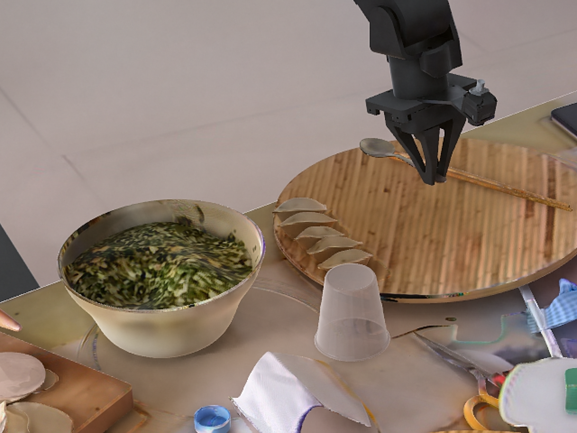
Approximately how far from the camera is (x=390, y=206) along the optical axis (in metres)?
2.078

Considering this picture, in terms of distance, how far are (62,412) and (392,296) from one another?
359mm

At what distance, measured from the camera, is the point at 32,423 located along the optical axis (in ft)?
5.774

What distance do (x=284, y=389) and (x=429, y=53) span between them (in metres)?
0.386

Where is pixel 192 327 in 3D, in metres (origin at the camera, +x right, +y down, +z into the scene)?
(-0.091, 0.106, 1.837)

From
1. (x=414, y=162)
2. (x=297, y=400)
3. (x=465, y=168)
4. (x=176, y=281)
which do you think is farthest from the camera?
(x=465, y=168)

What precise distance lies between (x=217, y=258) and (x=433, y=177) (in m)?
0.247

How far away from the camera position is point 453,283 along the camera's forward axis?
1.932 m

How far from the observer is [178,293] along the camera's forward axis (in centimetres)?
185.3

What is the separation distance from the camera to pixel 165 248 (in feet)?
6.285

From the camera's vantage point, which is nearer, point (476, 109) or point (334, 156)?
point (476, 109)

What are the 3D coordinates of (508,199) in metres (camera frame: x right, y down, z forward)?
(0.235, -0.018, 2.072)

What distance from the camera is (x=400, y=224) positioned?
204.3 centimetres

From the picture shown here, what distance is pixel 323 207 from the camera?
2047 millimetres

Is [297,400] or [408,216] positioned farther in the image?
[408,216]

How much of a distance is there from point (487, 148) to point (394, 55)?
0.952 feet

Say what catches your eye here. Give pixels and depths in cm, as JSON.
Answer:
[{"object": "clear plastic cup", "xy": [341, 290], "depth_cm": 184.1}, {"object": "white hand fan", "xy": [519, 392], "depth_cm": 180.0}, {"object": "metal spoon", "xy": [375, 148], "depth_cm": 208.8}]

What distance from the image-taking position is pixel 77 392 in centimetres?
180.0
